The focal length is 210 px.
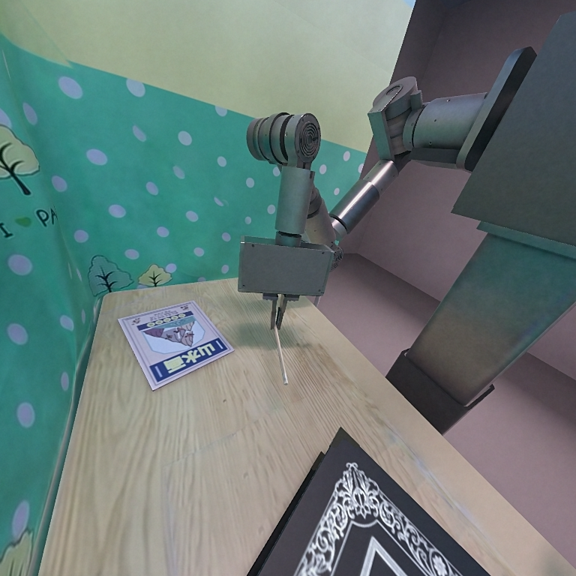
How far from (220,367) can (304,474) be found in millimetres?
215

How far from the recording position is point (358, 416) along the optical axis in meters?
0.375

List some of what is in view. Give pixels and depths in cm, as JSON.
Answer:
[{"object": "flat rectangular slab", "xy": [164, 344], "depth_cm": 42.2}]

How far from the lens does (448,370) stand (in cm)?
44.5

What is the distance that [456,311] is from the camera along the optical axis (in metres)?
0.424

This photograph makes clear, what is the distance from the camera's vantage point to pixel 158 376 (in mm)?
365

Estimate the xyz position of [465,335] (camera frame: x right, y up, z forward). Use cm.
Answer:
(34.5, -9.3, 41.4)

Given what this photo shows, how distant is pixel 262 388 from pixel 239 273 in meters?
0.214

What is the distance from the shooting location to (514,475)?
3.444 ft

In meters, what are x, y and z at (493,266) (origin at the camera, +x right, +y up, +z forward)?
(0.357, 0.037, 0.370)

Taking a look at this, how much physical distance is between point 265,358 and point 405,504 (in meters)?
0.292

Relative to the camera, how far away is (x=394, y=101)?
0.475 meters

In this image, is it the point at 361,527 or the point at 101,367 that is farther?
the point at 101,367

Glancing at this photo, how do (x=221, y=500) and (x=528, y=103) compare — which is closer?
(x=221, y=500)

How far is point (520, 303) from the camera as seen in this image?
1.134 ft

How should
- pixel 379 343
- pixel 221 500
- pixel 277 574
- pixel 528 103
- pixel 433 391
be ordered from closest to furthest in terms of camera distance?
pixel 277 574
pixel 221 500
pixel 528 103
pixel 433 391
pixel 379 343

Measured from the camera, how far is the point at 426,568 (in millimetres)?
192

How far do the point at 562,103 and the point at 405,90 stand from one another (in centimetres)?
28.9
